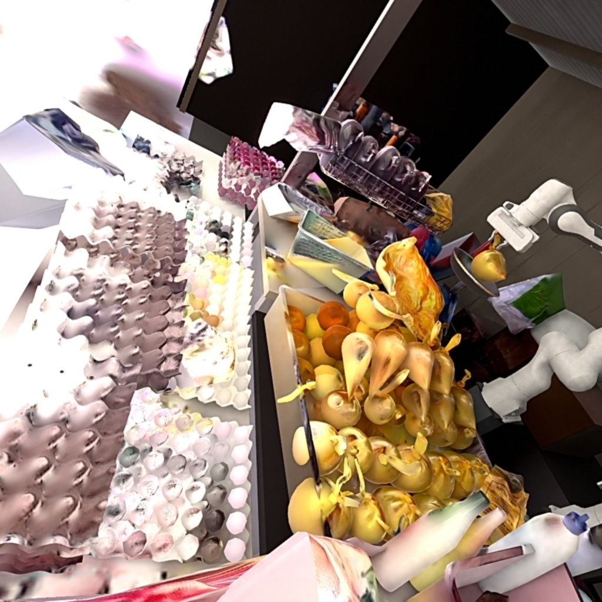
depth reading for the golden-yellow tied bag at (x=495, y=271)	55 in
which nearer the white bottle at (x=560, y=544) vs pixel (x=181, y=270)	the white bottle at (x=560, y=544)
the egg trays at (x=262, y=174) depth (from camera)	67 in
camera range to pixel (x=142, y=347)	32 in
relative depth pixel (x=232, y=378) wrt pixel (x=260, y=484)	6 in
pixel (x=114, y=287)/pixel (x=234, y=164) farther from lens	pixel (x=234, y=164)
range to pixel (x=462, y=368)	91 in
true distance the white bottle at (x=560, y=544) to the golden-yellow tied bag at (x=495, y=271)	38 in
